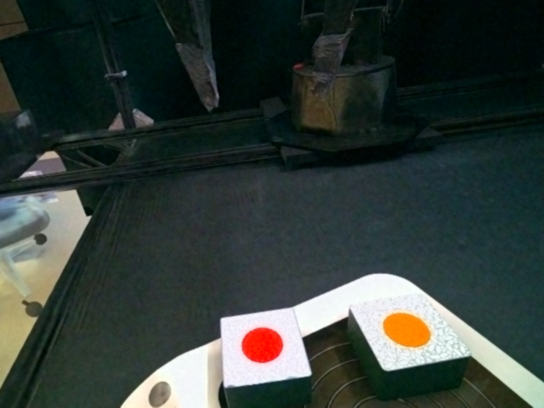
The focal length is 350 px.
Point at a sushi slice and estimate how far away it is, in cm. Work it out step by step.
Location: (410, 366)
Endpoints: (357, 354), (458, 337)
Size in pixels = √((458 − 357)² + (354 − 337)²) = 102 px
Actual size ≈ 4.3 cm
Distance = focal length × actual size ÷ size in pixels = 350 × 4.3 ÷ 102 = 14.8 cm
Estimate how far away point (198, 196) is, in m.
0.399
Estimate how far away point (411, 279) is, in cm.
25.3
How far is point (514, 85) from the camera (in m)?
0.596
